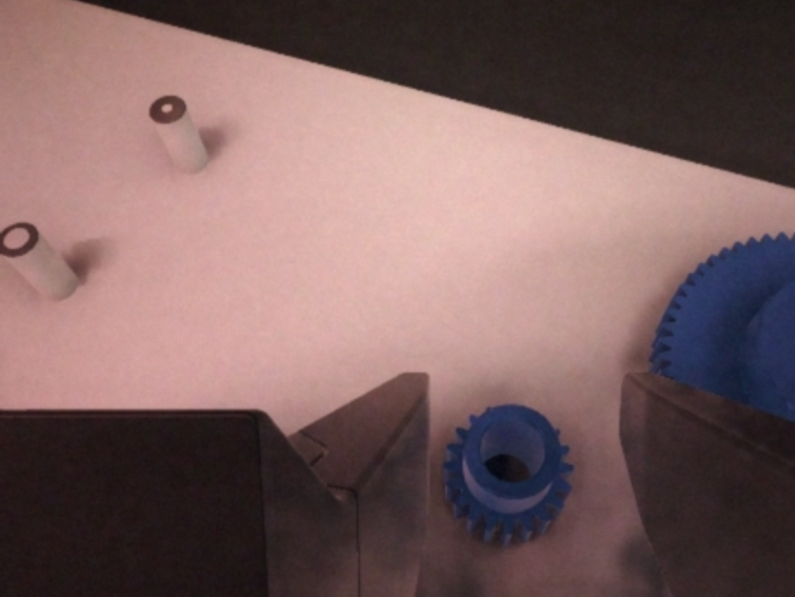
[INFO] lateral move to align with pixel column 456, row 68 (millimeters): left by 9
[INFO] lateral move to align with pixel column 614, row 423 (millimeters): right by 21
[INFO] approach-axis distance from fingertips to pixel column 614, row 423 (millimeters): 30
[INFO] wrist cam up-down from the gripper axis to pixel column 456, row 68 (millimeters): up by 50
[INFO] Aim at pixel column 614, row 423 image vertical direction: down
